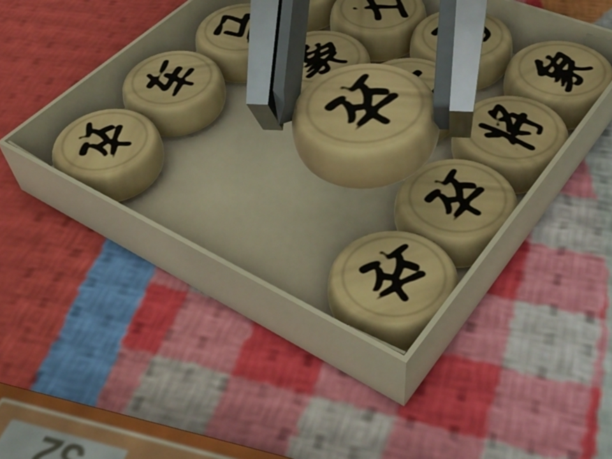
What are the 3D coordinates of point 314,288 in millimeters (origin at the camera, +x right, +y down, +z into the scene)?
(2, 14, 200)

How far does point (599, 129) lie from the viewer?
0.226 metres

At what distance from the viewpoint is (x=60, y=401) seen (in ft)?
0.537

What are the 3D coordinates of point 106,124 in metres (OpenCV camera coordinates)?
(-0.053, -0.028, 0.228)

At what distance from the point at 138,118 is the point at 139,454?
0.336 ft

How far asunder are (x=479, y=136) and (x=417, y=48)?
41 millimetres

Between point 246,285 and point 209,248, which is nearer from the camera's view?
point 246,285

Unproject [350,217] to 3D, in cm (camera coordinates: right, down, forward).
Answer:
(1.1, -0.3, 21.5)

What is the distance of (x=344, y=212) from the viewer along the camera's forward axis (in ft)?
0.709

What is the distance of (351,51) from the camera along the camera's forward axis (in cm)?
24.2

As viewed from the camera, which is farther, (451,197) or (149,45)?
(149,45)

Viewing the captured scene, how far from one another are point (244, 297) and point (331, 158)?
46 mm

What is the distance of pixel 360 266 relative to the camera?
0.619 feet

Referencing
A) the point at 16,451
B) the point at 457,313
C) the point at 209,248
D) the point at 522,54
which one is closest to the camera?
the point at 16,451

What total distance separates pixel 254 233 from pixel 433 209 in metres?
0.045

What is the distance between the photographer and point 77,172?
21.6cm

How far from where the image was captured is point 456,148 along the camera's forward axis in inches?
8.52

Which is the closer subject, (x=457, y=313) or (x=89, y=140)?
(x=457, y=313)

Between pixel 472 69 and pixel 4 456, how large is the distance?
0.359 feet

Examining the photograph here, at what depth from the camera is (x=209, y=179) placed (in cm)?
22.8

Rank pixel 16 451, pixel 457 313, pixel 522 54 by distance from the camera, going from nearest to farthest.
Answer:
pixel 16 451 < pixel 457 313 < pixel 522 54

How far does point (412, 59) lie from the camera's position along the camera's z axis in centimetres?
23.8

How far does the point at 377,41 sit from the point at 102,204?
3.72 inches
